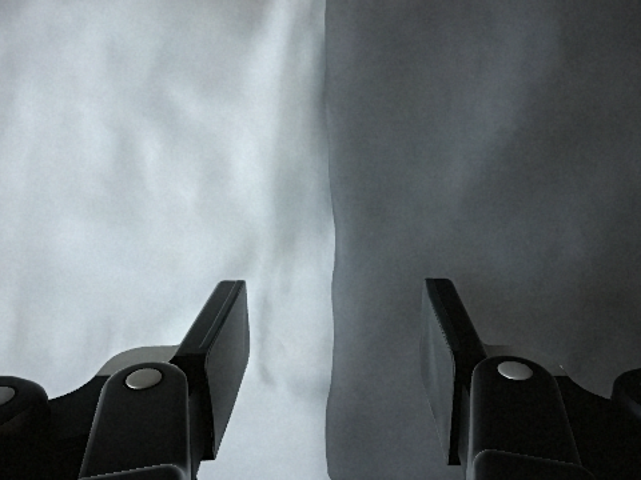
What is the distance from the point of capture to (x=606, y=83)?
0.155 meters

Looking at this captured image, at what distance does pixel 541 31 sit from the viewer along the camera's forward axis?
151mm

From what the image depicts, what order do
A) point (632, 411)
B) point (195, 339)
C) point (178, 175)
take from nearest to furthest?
1. point (632, 411)
2. point (195, 339)
3. point (178, 175)

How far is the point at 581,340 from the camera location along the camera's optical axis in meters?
0.175

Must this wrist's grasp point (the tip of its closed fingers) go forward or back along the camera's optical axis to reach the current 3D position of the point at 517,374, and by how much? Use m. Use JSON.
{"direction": "back", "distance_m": 0.051}

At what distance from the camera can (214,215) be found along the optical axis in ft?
0.589

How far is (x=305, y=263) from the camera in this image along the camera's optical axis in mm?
185

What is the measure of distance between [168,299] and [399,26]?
0.130 metres

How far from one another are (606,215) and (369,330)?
0.095 meters

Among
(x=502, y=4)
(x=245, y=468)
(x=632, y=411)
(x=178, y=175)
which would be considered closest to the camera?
(x=632, y=411)

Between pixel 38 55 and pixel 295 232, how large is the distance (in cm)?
10.9

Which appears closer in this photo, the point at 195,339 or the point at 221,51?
the point at 195,339

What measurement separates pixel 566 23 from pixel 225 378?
150mm

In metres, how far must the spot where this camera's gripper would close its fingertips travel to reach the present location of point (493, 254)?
0.082

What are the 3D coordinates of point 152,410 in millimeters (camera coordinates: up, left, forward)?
(-23, 22, 64)

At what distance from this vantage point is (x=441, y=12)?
15.7cm

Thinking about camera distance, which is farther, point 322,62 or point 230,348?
point 322,62

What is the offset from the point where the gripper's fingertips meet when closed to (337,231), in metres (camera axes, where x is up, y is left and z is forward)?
(0.022, -0.003, 0.055)

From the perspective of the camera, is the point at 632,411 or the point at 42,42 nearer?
the point at 632,411

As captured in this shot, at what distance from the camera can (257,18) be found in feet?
0.544

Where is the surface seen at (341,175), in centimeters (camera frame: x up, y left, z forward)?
(2.3, -0.7, 16.8)

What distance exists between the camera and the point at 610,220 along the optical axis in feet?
0.544

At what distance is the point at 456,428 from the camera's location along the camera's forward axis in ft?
0.261

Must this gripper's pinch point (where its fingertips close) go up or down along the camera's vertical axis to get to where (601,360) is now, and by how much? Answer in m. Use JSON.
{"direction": "down", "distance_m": 0.027}

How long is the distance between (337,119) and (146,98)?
0.219 ft

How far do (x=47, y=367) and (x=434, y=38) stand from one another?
0.193m

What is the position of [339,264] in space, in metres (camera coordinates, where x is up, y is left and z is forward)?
(-0.009, -0.007, 0.175)
